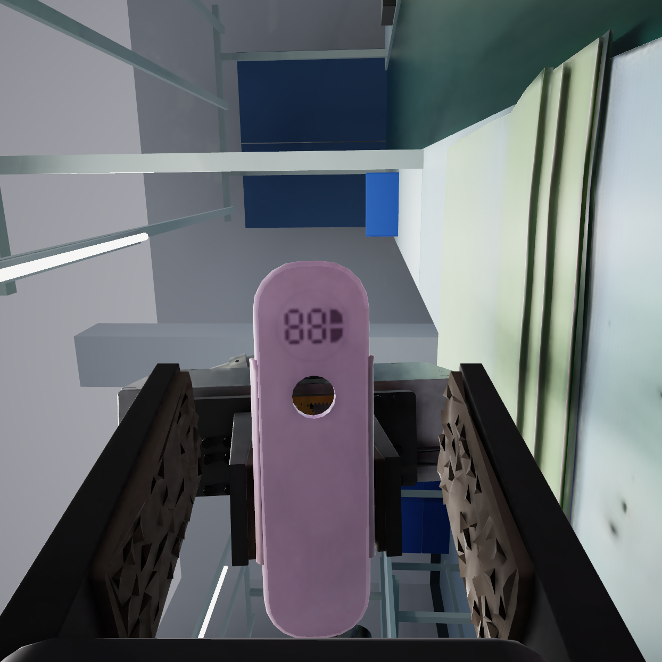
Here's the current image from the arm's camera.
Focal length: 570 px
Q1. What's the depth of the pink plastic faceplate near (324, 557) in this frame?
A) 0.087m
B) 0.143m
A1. B

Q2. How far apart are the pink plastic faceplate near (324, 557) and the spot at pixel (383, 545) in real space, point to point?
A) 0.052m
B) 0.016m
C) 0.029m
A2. B

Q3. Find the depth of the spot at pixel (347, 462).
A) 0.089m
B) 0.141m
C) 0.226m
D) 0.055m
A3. B

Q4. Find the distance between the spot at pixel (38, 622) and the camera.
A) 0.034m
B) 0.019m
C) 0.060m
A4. C

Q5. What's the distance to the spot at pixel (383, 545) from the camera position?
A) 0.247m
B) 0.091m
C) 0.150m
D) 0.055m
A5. C

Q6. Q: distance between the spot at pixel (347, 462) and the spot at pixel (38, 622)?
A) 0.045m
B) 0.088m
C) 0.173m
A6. B

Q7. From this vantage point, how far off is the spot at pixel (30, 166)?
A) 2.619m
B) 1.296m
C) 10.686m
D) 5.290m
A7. B

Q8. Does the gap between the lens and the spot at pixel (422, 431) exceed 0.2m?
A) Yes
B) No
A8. A

